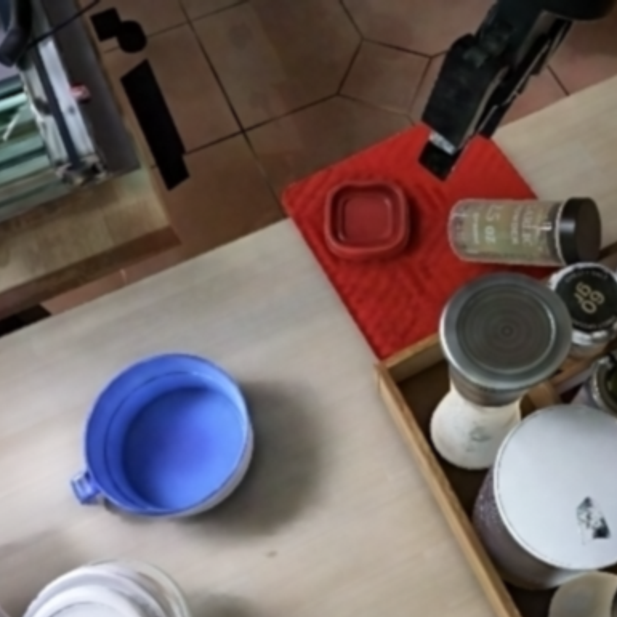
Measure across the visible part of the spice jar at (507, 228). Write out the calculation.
Actual size ≈ 4.5 cm
Endpoints: (507, 262), (508, 200)
Size in the image = √((508 - 507)² + (262 - 200)²) = 62 px
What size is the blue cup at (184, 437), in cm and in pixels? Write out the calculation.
Actual size ≈ 11.3 cm
Endpoints: (86, 422), (253, 448)
Size in the image = √((253 - 86)² + (448 - 422)²) = 169 px
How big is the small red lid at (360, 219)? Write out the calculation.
Actual size ≈ 6.6 cm
Endpoints: (325, 219), (408, 219)
Size in the image = 408 - 325 = 83 px
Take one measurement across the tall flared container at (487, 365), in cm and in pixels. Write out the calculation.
Actual size ≈ 5.1 cm
Endpoints: (439, 331), (525, 392)
Size in the image = √((525 - 439)² + (392 - 331)²) = 105 px
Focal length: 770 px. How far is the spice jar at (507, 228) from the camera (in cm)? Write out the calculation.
Distance = focal length × actual size / size in the image = 770 × 4.5 / 62 = 55.9 cm
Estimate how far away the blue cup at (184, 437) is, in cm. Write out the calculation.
Distance = focal length × actual size / size in the image = 770 × 11.3 / 169 = 51.5 cm
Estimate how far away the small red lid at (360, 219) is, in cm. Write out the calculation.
Distance = focal length × actual size / size in the image = 770 × 6.6 / 83 = 61.2 cm
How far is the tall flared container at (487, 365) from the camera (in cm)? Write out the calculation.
Distance = focal length × actual size / size in the image = 770 × 5.1 / 105 = 37.4 cm
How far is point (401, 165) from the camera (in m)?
0.64
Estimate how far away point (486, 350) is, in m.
0.37
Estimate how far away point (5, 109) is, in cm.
67.0
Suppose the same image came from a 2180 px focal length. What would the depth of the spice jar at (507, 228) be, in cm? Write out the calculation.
Distance = focal length × actual size / size in the image = 2180 × 4.5 / 62 = 158.2 cm
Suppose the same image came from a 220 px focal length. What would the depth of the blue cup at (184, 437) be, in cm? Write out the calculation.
Distance = focal length × actual size / size in the image = 220 × 11.3 / 169 = 14.7 cm
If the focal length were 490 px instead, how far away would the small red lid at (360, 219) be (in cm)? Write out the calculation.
Distance = focal length × actual size / size in the image = 490 × 6.6 / 83 = 39.0 cm
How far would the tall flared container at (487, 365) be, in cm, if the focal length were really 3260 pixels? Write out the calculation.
Distance = focal length × actual size / size in the image = 3260 × 5.1 / 105 = 158.3 cm
